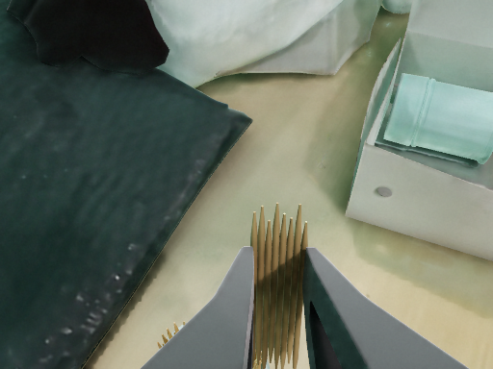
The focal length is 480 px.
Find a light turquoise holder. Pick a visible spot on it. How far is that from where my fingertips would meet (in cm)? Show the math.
Where the fingertips would meet: at (278, 263), depth ≈ 13.3 cm
Light turquoise holder: at (435, 105), depth ≈ 31.0 cm
Ahead = object depth - fingertip depth = 31.0 - 13.3 = 17.7 cm
Right of the fingertips ≈ 11.4 cm
Down from the fingertips ≈ -7.4 cm
Straight-line distance = √(ahead² + right² + down²) = √(17.7² + 11.4² + (-7.4)²) = 22.3 cm
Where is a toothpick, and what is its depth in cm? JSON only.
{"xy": [285, 305], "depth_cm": 13.9}
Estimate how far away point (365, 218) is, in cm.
30.0
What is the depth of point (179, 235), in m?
0.299
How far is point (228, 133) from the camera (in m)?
0.327
